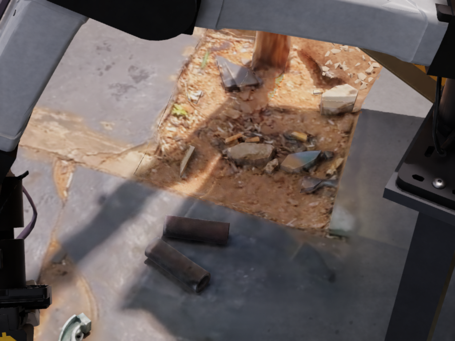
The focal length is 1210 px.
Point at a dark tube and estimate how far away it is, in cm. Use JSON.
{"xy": [201, 232], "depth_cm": 145.3}
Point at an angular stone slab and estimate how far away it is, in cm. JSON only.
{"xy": [293, 165], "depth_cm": 159.7}
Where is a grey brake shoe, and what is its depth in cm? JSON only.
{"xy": [73, 323], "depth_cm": 135.3}
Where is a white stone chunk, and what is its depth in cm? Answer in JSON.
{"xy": [347, 96], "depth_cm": 166.9}
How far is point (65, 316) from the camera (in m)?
1.378
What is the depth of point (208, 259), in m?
1.453
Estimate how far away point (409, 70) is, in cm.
140.3
